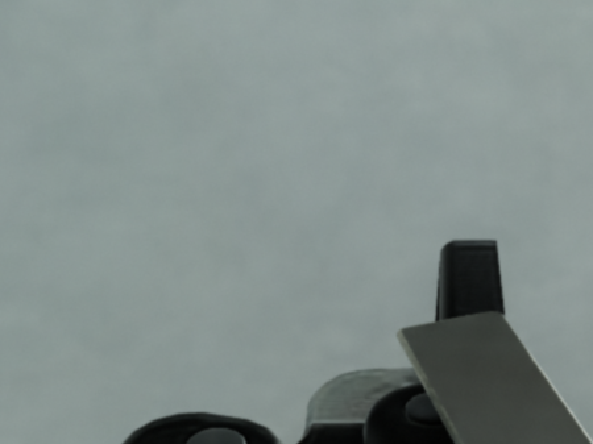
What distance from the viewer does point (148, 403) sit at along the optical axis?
256 mm

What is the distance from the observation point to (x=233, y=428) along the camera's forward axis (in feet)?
0.407

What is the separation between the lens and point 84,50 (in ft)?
0.809

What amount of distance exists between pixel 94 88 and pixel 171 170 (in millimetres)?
19

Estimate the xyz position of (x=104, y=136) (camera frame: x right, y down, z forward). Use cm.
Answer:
(-3.2, -1.5, 24.9)

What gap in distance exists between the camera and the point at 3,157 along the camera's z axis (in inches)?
9.92

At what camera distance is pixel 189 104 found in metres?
0.245

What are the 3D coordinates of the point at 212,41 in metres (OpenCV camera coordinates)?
(-0.014, -0.030, 0.243)

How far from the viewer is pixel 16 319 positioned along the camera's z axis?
0.843 ft

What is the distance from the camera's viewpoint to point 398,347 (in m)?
0.248

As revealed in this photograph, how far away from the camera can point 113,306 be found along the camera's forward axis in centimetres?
25.4

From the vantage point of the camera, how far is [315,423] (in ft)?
0.445

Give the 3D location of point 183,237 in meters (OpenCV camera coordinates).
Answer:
(-0.019, 0.003, 0.250)
